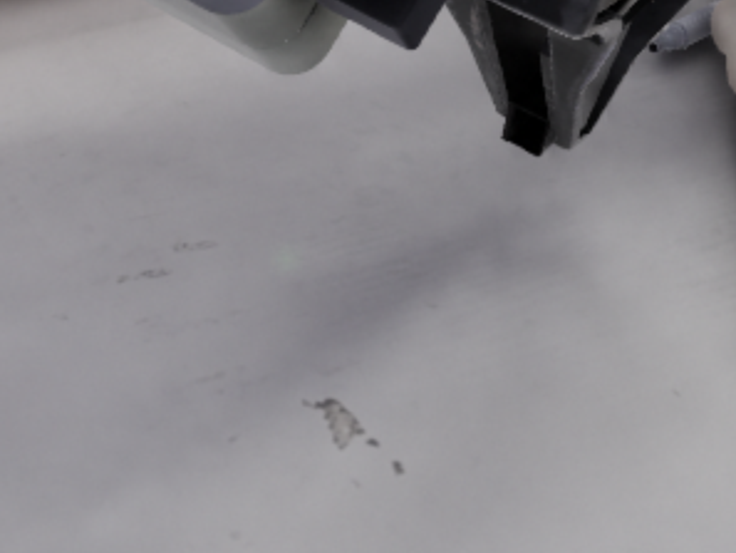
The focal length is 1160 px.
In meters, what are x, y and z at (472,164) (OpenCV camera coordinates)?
(0.030, -0.032, 0.336)

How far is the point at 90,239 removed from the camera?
0.993 ft

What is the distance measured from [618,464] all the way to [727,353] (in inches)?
1.93

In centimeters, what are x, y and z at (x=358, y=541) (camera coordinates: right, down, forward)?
(-0.2, 5.6, 24.5)

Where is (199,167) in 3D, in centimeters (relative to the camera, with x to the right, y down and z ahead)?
(-4.7, -3.0, 32.6)

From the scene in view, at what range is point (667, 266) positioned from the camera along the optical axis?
31.2cm

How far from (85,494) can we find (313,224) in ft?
0.326

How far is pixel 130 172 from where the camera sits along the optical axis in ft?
1.057

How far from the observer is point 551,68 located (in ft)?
0.839

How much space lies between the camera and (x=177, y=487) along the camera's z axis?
25.1 cm

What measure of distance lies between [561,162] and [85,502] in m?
0.169

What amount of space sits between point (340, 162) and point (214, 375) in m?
0.085

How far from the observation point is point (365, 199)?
0.322m

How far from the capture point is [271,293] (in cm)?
29.4

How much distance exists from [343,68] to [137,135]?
0.230ft

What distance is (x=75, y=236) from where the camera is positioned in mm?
303

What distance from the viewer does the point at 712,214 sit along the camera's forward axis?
1.078 ft
